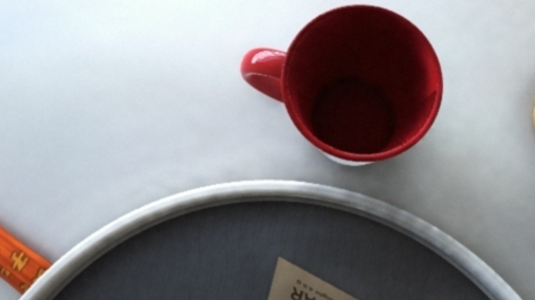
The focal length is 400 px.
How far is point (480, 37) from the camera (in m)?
0.33
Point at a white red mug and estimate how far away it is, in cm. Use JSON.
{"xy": [334, 78], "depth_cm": 31.5}
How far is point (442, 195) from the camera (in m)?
0.32
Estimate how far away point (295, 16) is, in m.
0.34
